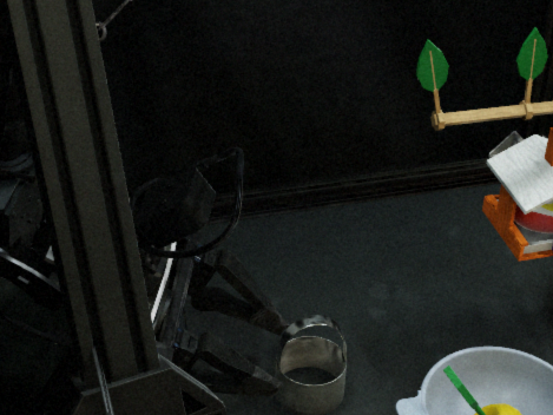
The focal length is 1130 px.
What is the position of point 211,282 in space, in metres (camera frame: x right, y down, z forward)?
(-0.057, 0.066, 0.999)

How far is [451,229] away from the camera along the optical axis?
3.531 feet

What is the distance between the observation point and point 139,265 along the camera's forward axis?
0.586 metres

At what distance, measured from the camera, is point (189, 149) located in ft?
3.421

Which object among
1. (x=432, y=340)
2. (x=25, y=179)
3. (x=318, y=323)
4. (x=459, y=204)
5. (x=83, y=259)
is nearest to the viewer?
(x=83, y=259)

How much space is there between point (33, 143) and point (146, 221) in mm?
223

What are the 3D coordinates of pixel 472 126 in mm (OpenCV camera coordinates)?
(196, -81, 1122)

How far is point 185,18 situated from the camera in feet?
3.169

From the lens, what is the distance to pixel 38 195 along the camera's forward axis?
80.2cm

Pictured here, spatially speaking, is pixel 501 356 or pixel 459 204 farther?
pixel 459 204

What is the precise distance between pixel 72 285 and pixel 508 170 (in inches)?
16.50

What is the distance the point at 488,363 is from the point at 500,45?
35.1cm

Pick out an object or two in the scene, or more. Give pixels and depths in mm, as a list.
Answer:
- small house-shaped box (524,163): 872 mm
- metal cutter (300,348): 899 mm

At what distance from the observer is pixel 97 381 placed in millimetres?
590

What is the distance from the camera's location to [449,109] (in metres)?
1.102

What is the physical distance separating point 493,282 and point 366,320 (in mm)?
132

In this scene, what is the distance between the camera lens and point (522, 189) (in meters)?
0.853

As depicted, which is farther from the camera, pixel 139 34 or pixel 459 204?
pixel 459 204
